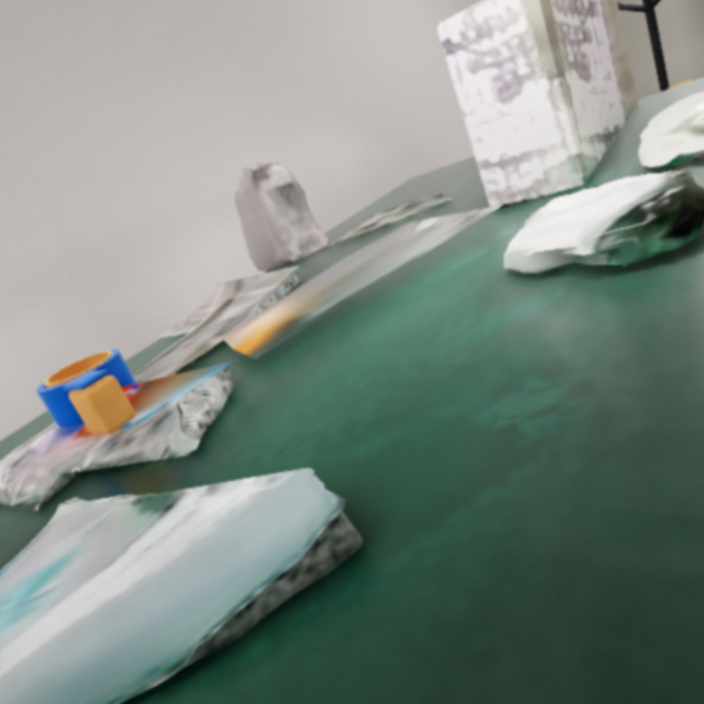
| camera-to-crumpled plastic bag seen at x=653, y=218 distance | 46 cm |
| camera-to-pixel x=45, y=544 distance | 37 cm |
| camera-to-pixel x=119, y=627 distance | 28 cm |
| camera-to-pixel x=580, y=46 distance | 88 cm |
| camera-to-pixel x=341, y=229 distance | 137 cm |
